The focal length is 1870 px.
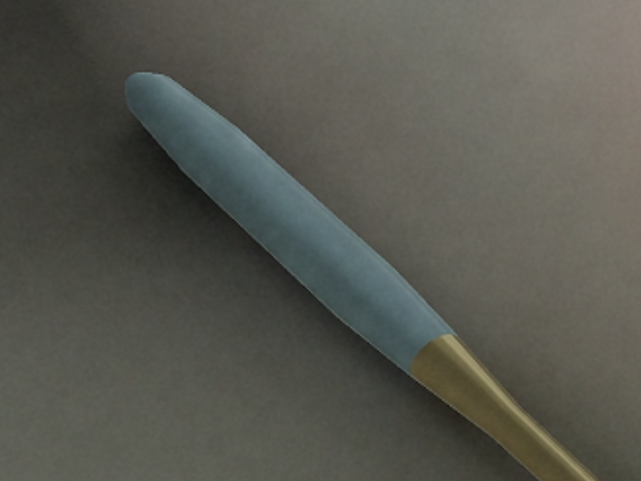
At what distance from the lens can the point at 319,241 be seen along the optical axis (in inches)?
10.97

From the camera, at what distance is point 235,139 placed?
300 mm

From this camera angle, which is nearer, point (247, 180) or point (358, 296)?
point (358, 296)

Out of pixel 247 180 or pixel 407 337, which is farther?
pixel 247 180

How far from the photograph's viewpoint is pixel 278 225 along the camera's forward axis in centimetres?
28.3

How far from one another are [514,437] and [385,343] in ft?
0.086

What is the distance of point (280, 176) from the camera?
29.2 cm

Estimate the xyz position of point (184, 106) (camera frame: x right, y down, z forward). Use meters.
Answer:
(-0.022, -0.022, 0.308)

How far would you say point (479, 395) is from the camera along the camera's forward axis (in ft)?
0.830

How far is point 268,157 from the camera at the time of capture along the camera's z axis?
0.298 m

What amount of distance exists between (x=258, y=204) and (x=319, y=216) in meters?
0.010

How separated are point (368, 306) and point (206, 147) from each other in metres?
0.047

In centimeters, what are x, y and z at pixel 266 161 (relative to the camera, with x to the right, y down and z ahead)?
(-0.8, -1.2, 29.5)

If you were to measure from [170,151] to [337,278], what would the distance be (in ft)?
0.150

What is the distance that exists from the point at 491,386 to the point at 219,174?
6.4cm

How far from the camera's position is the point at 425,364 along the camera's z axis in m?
0.259

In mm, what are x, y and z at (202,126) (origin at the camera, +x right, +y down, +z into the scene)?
(-19, -18, 303)

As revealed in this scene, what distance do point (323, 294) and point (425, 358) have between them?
0.022 meters

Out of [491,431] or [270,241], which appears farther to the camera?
[270,241]

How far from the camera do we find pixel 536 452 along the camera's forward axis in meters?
0.245

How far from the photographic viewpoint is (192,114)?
306mm
